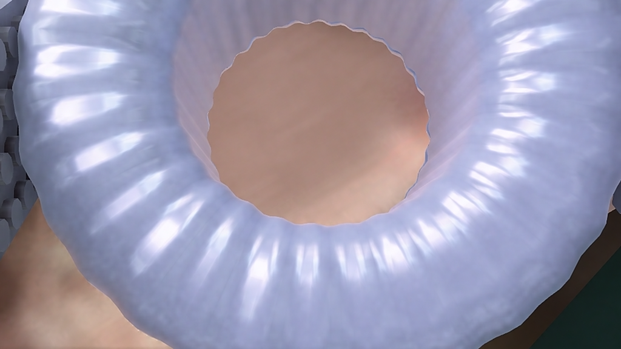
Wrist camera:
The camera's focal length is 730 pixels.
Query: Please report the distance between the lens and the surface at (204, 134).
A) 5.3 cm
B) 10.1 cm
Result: B) 10.1 cm
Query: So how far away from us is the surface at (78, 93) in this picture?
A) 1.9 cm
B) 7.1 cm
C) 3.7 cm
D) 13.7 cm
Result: B) 7.1 cm
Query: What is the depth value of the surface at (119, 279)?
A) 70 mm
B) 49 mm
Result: A) 70 mm
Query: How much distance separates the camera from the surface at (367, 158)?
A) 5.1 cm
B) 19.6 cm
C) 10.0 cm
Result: B) 19.6 cm
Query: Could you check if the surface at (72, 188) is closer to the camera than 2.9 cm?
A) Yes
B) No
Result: B) No
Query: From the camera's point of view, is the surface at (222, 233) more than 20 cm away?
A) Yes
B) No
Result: B) No
